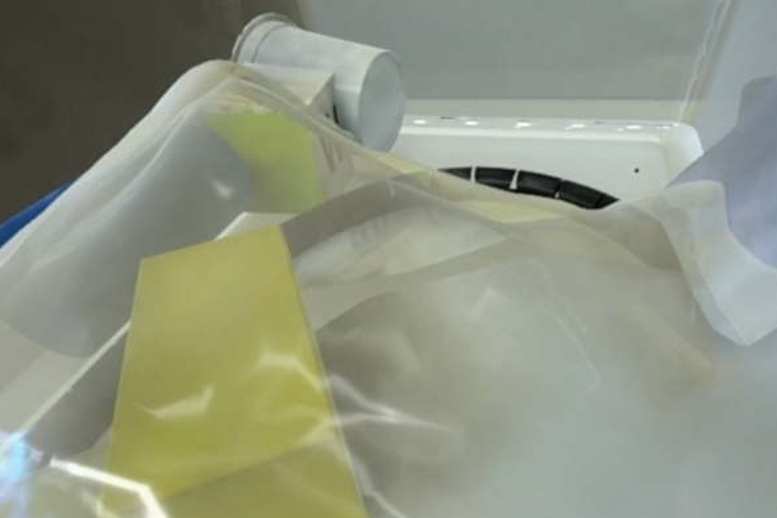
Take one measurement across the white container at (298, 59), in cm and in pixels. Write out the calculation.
Real span ≈ 6.0 cm
Opposite edges: (242, 31), (404, 112)
Span in the image = √((404 − 242)² + (112 − 31)²) = 181 px
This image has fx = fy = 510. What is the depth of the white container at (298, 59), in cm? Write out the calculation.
Distance = focal length × real span / span in the image = 510 × 6.0 / 181 = 16.9 cm
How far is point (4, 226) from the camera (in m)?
0.100
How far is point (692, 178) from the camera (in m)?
0.105
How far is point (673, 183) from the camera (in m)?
0.110
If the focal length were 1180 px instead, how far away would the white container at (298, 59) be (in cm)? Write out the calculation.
Distance = focal length × real span / span in the image = 1180 × 6.0 / 181 = 39.1 cm
